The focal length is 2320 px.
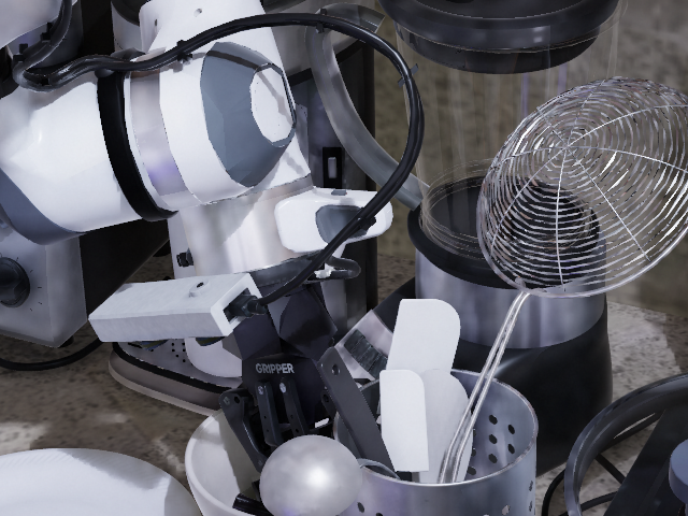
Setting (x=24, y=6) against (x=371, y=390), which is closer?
(x=24, y=6)

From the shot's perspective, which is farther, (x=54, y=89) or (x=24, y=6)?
(x=54, y=89)

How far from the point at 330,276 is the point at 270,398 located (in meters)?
0.107

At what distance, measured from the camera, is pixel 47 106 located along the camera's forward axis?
4.449 ft

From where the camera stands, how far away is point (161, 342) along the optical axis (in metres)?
1.444

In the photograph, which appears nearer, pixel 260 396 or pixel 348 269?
pixel 348 269

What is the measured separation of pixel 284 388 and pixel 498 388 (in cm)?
14.8

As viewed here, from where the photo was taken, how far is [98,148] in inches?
52.86

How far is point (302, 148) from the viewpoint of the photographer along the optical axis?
167.0 centimetres

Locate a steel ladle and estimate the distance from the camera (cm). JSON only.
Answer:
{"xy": [286, 473], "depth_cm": 126.8}

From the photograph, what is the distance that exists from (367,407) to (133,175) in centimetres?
19.1

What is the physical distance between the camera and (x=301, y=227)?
1433mm

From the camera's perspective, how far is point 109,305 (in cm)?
145.3

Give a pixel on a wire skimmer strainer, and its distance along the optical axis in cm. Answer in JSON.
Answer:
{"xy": [525, 123], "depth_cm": 141.9}

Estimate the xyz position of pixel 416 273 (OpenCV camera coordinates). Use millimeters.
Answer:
(50, 11, 1598)

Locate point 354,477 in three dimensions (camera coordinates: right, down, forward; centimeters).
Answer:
(0.6, 12.1, 127.5)

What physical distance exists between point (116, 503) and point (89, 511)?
0.062 feet

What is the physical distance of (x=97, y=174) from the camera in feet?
4.423

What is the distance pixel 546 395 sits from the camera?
1577mm
